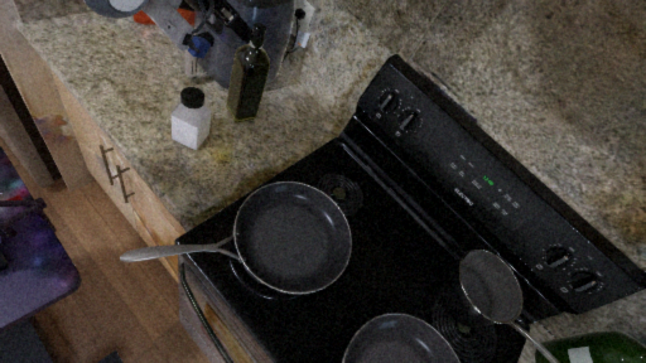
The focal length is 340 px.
Looking at this photo, what's the depth of the small dark pot @ (480, 277)?
1: 36.4 in 2: 175.7 in 3: 16.6 in 4: 80.0 in
-> 1
The dark green bottle @ (254, 59) is it farther from camera than the spot at (221, 121)?
1: No 2: Yes
-> 1
Which of these two is further from the camera: the black frying pan @ (287, 257), the spot at (141, 17)?
1: the spot at (141, 17) 2: the black frying pan @ (287, 257)
-> 1
In terms of distance from the camera, by what margin does the spot at (0, 139) exceed the spot at (212, 276)?
1: 18.6 in 2: 36.5 in
-> 2
